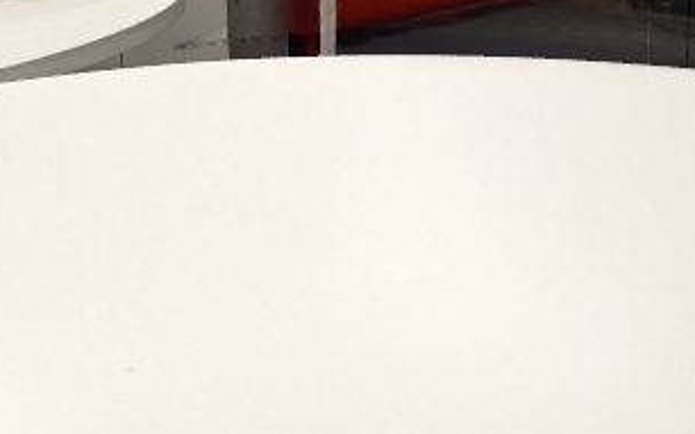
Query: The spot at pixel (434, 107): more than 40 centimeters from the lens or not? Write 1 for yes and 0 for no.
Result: 1
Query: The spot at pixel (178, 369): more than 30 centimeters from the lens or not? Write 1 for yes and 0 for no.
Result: 1
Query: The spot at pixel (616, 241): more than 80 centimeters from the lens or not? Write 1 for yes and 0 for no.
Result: 0
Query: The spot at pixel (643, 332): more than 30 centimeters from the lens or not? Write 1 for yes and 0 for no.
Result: 1
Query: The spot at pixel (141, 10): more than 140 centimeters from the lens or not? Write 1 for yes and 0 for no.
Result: 0
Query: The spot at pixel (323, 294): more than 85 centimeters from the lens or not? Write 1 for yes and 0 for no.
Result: 0
